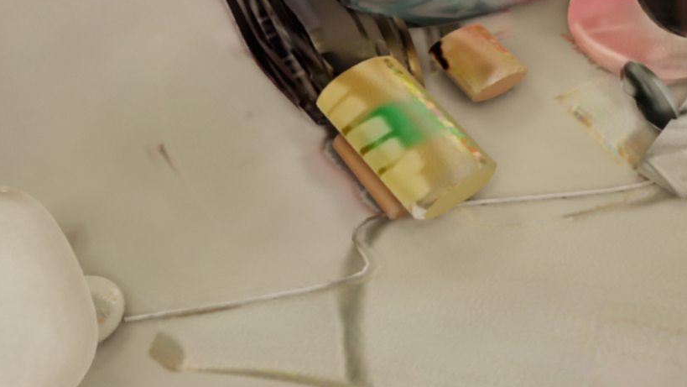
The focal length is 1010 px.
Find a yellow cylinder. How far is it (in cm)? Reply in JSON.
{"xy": [414, 141], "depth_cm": 107.7}
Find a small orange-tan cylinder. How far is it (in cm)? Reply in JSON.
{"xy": [476, 58], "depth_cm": 118.0}
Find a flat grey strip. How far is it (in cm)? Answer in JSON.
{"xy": [675, 158], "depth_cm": 107.6}
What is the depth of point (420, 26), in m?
1.272
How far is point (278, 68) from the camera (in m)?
1.228
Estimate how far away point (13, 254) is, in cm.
81.0
